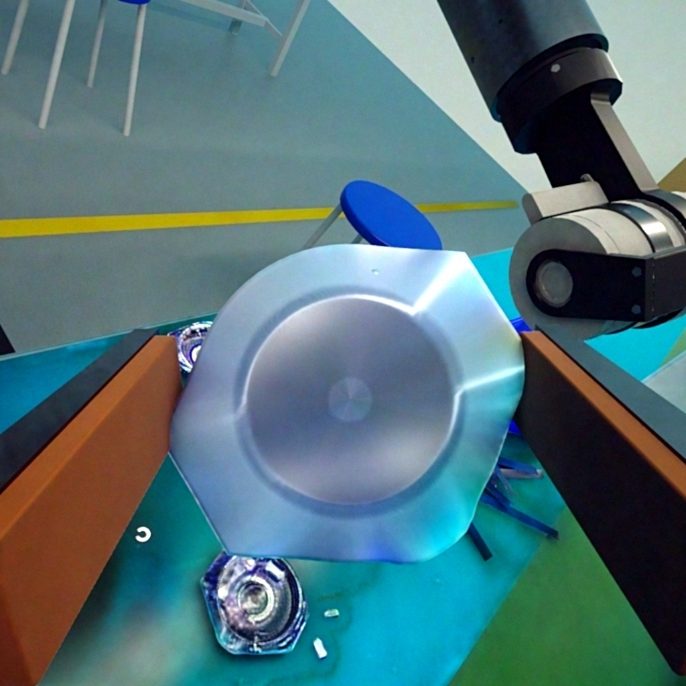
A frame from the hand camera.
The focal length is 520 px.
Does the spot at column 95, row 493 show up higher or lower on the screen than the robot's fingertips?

lower

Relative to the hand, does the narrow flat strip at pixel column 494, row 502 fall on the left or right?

right

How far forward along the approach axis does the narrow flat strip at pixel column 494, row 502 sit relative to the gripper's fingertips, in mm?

253mm

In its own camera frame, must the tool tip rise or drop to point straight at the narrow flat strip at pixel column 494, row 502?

down

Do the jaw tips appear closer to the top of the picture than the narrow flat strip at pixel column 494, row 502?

yes

